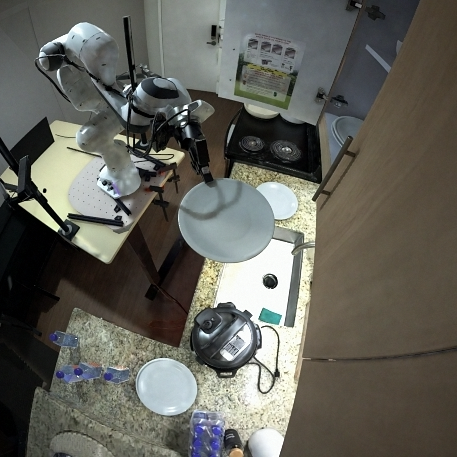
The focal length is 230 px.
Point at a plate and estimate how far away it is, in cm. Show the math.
Position in the image: (220, 221)
Opposite edges: (178, 220), (274, 220)
Size in the image = 274 - 178 = 96 px
Real size ≈ 22.4 cm
Depth = focal length × real size / size in the image = 230 × 22.4 / 96 = 53.7 cm
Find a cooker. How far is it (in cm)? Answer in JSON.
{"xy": [234, 328], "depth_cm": 69.9}
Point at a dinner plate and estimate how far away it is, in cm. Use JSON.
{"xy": [159, 387], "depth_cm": 79.9}
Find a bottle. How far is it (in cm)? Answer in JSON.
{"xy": [122, 374], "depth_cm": 73.5}
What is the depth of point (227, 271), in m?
1.260
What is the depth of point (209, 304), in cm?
101.2
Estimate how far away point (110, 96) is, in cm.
53.0
